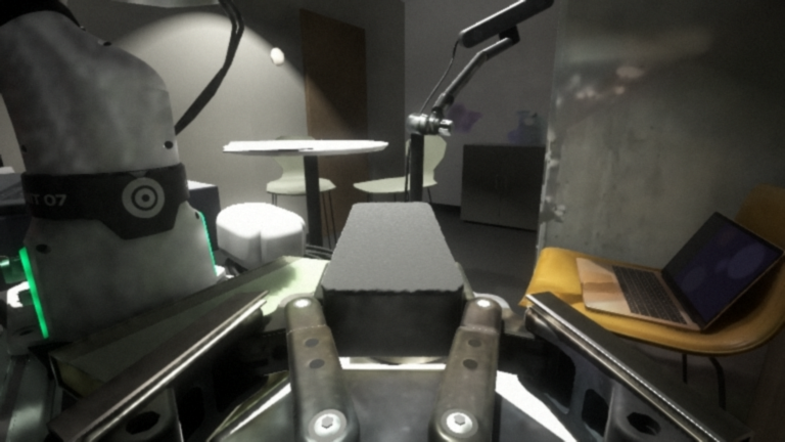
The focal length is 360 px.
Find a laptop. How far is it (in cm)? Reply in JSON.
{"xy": [711, 255], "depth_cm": 84.4}
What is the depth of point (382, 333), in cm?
12.8
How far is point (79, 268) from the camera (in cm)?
29.4
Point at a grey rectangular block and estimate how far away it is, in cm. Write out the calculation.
Location: (370, 289)
Endpoints: (322, 280), (461, 278)
Size in the image = sqrt((461 - 322)**2 + (280 - 278)**2) = 139 px
Physical size ~ 5.0 cm
Depth = focal length * physical size / size in the image = 360 * 5.0 / 139 = 12.9 cm
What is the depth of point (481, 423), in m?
0.070
